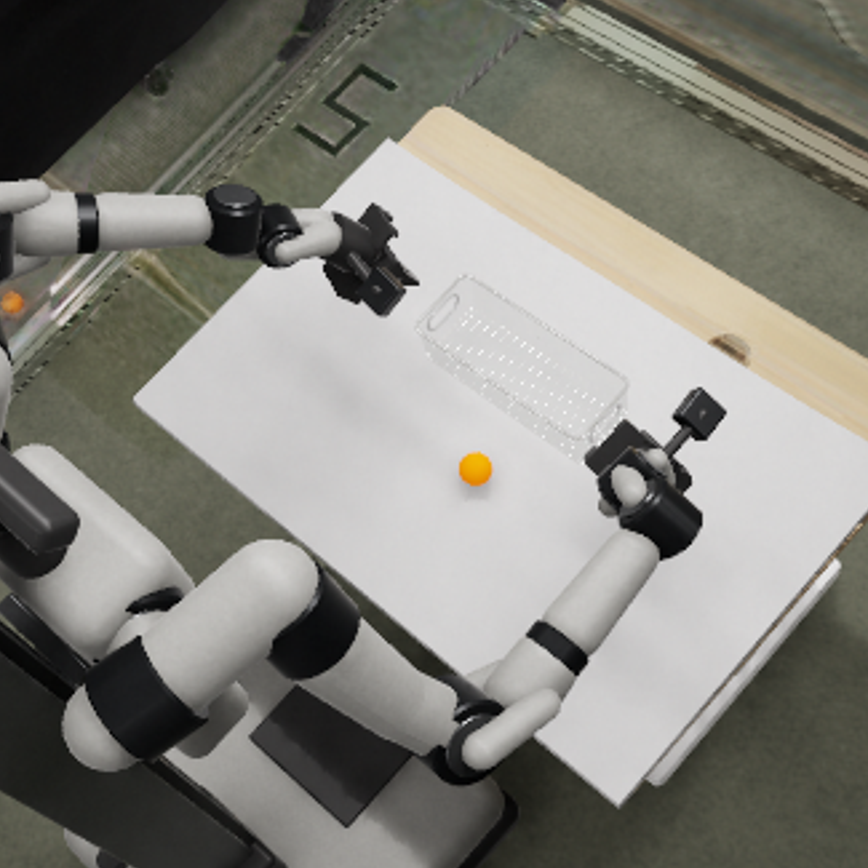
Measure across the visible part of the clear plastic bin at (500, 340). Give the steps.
Real span ≈ 11.1 cm
Edges: (496, 405), (550, 328)
Span in pixels = √((550 − 496)² + (405 − 328)²) = 94 px
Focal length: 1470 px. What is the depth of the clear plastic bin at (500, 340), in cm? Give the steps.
Depth = focal length × real span ÷ span in pixels = 1470 × 11.1 ÷ 94 = 173.6 cm
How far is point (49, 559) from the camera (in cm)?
123.6
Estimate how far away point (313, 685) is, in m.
1.253
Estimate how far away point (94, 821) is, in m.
1.542
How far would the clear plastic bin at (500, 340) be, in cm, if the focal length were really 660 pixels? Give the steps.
Depth = focal length × real span ÷ span in pixels = 660 × 11.1 ÷ 94 = 77.9 cm
